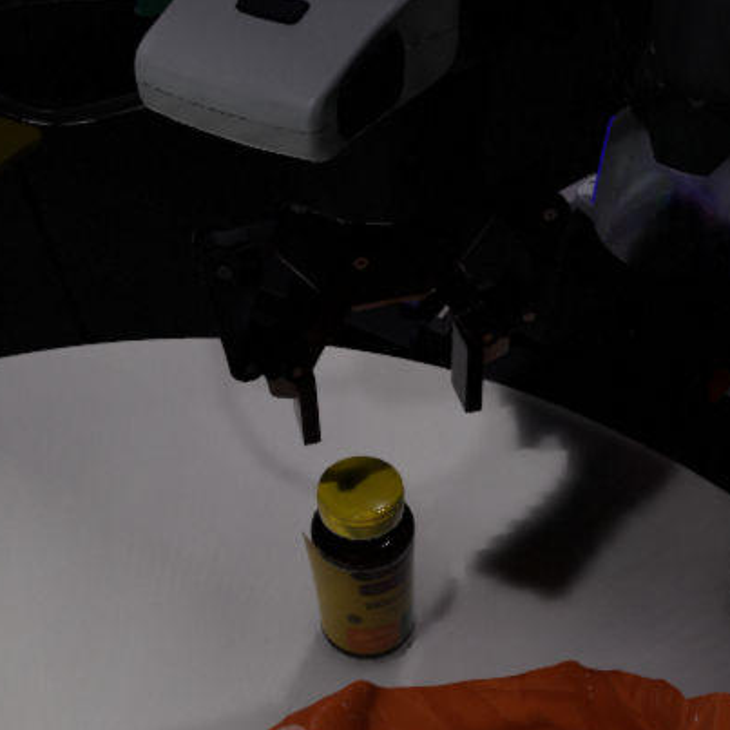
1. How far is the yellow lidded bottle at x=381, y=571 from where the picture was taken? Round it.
53 cm
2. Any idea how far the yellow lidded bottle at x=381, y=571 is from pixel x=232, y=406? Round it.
23 cm
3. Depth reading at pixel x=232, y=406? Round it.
72 cm
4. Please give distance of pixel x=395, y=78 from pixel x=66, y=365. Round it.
49 cm
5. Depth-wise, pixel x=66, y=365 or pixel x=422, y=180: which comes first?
pixel x=422, y=180
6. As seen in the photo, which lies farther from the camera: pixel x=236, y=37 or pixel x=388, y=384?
pixel x=388, y=384
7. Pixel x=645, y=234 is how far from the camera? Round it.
87 cm
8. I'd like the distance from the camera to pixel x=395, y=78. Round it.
33 cm
